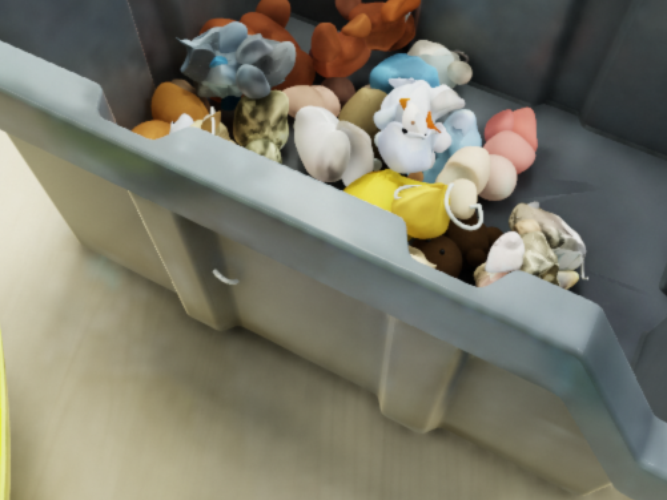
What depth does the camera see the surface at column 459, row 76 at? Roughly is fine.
46 cm
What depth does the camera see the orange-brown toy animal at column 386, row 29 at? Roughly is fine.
44 cm
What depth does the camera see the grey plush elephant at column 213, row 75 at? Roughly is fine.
41 cm
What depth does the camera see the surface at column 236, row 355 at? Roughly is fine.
39 cm
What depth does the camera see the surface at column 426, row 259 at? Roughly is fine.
37 cm
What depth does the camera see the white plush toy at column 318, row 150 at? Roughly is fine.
42 cm
